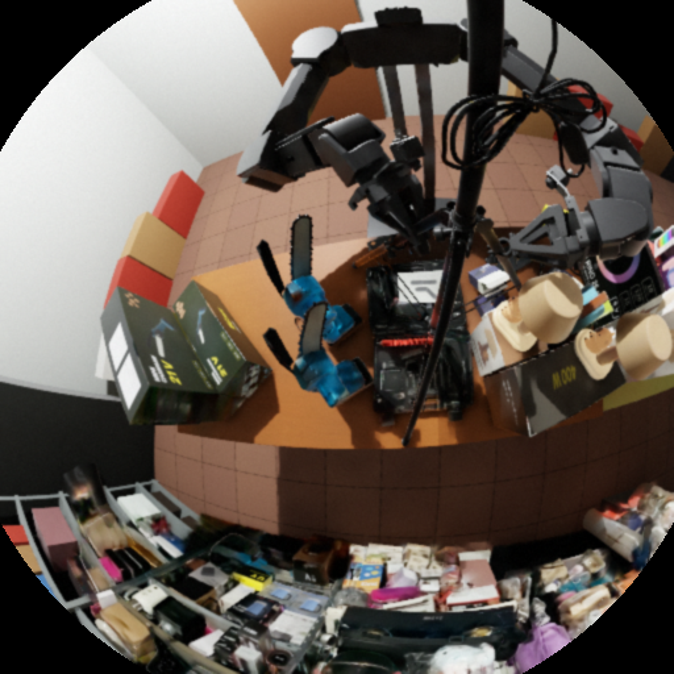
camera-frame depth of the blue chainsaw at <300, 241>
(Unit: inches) roughly 15.4 inches
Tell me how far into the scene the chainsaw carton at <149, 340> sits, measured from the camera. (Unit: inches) roughly 20.3 inches
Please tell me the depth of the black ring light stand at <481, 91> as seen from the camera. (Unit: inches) roughly 3.6 inches
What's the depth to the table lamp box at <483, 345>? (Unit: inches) roughly 19.7 inches
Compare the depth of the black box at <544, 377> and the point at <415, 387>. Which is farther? the point at <415, 387>
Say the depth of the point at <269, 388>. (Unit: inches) roughly 28.3 inches
